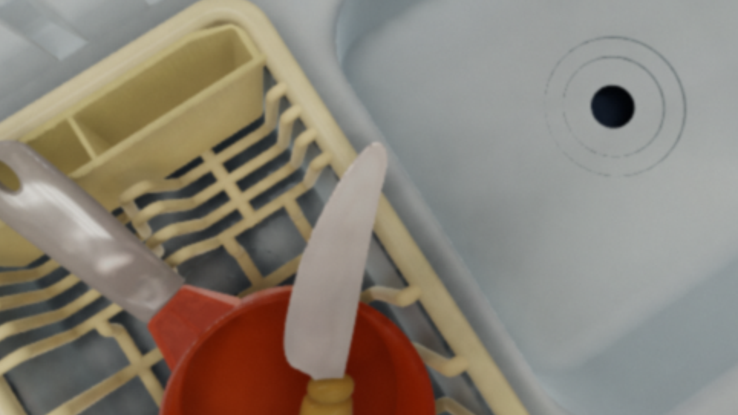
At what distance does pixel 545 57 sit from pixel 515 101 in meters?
0.02

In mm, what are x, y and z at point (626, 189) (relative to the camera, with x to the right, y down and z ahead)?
(107, -8, 259)

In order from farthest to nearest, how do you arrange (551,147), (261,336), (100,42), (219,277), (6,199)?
(551,147), (219,277), (261,336), (100,42), (6,199)

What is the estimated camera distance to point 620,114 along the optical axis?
284 mm

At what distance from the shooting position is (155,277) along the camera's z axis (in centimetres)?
16.8

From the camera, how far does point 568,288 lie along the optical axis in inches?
9.95

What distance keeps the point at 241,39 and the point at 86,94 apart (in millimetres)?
49

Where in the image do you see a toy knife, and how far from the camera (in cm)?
(313, 302), 17.8 cm

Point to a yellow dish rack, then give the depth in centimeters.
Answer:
(158,86), 18.3 centimeters

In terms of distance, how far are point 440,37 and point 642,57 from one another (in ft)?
0.29

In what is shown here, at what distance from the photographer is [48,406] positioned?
18.1cm

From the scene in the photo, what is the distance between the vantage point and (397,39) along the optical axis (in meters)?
0.25

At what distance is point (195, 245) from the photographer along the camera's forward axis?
187 mm

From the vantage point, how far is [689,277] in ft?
0.84

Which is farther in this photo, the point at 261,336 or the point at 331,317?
the point at 261,336

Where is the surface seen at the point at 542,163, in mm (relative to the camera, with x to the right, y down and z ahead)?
(71, -19, 255)

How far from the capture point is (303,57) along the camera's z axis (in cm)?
18.4

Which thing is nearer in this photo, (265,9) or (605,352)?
(265,9)

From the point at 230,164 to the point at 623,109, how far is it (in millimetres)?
181
